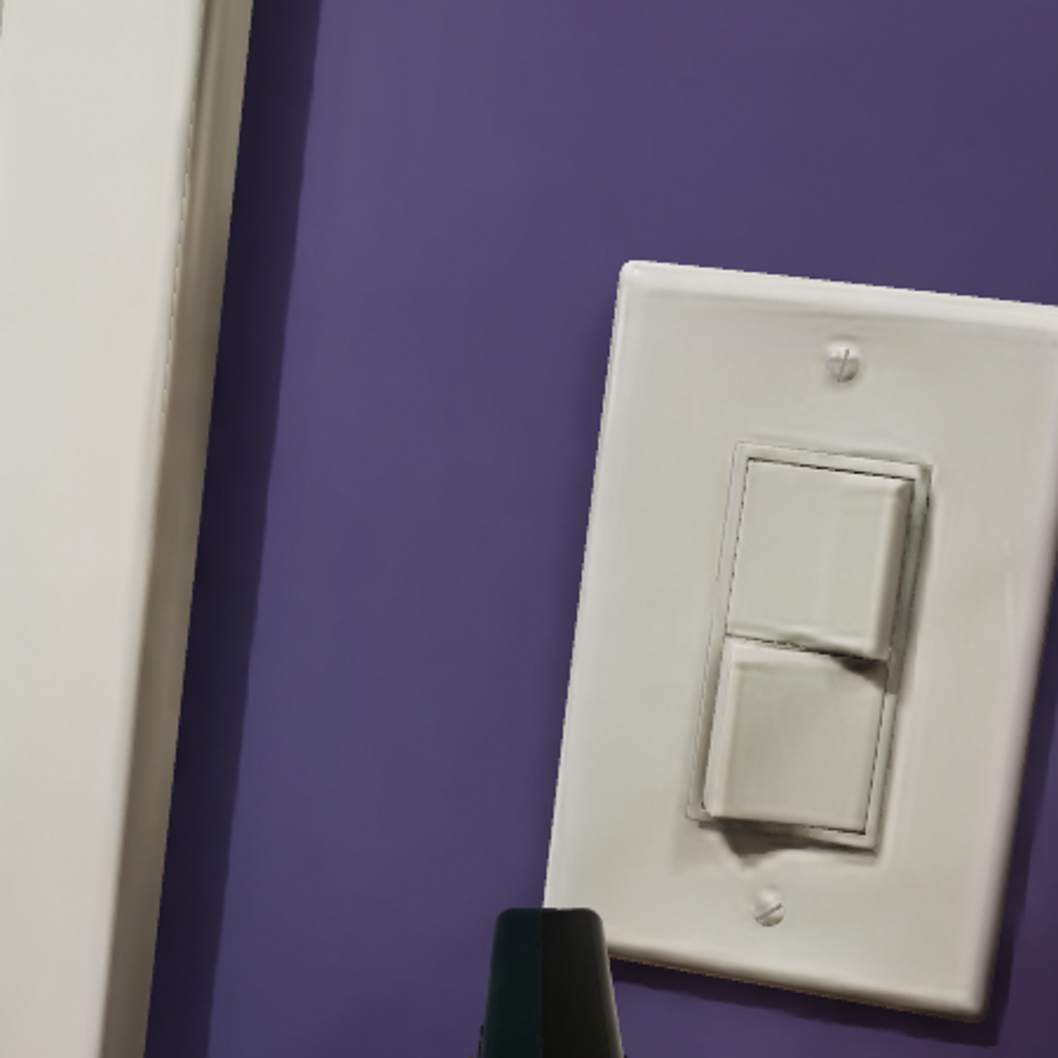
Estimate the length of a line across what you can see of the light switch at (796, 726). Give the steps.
Physical size ≈ 12.4 cm
Edges: (759, 985), (860, 284)
Size in the image = √((860 - 759)² + (985 - 284)²) = 708 px
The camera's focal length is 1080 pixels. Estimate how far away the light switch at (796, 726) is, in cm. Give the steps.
Distance from the camera = focal length · physical size / size in the image = 1080 · 12.4 / 708 = 18.9 cm
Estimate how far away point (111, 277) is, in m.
0.189
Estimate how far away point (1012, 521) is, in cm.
18.1
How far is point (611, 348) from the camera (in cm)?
19.1
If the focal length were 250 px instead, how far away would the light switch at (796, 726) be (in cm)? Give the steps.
Distance from the camera = focal length · physical size / size in the image = 250 · 12.4 / 708 = 4.4 cm
